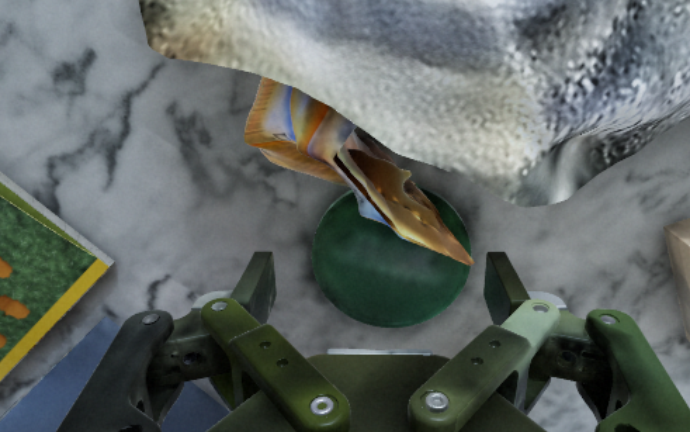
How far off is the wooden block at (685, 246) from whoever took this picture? 23.2cm
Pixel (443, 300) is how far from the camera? 27.1cm
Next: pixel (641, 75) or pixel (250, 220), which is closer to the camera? pixel (641, 75)
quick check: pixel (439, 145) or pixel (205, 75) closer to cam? pixel (439, 145)
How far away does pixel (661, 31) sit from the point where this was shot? 16.0cm
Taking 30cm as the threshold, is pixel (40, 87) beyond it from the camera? no
